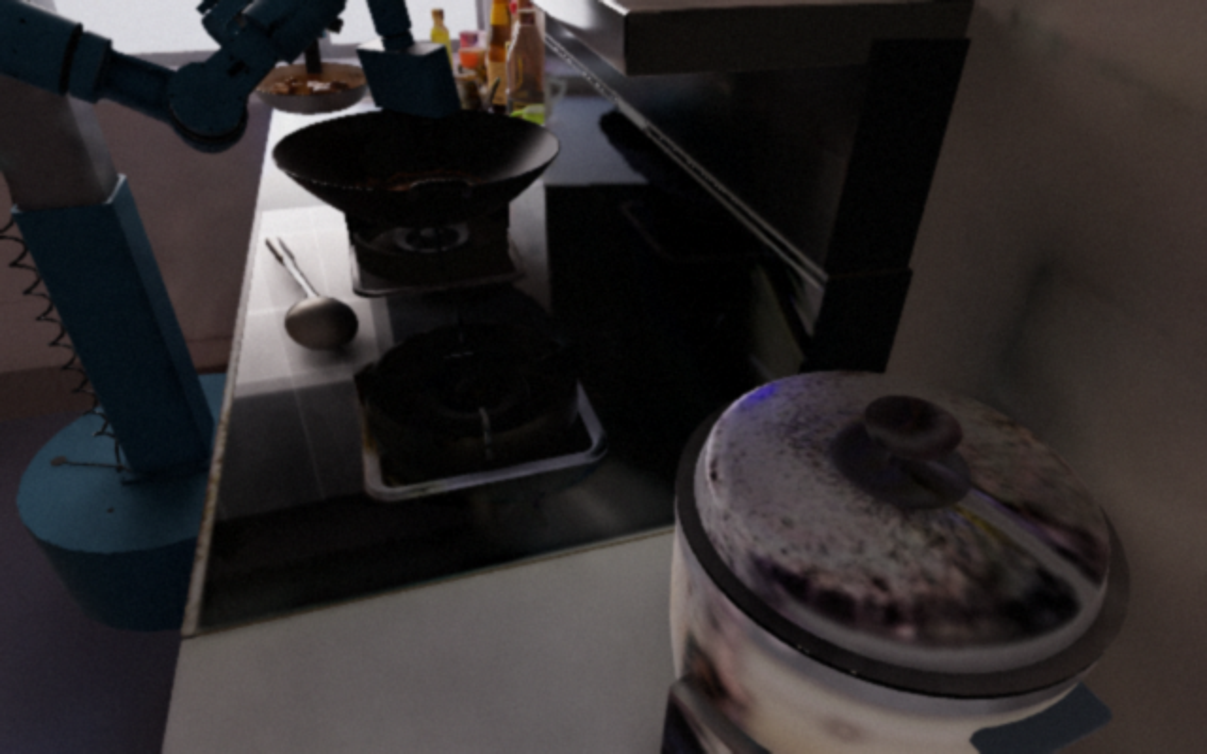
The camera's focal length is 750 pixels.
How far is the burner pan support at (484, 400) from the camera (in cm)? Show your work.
True span ≈ 23.8 cm
Endpoints: (373, 364), (569, 428)
Span in the image = √((569 - 373)² + (428 - 364)²) = 206 px
Depth = focal length × true span / span in the image = 750 × 23.8 / 206 = 86.7 cm
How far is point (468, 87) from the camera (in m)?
1.691
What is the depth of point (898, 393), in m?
0.499
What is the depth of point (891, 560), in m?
0.380
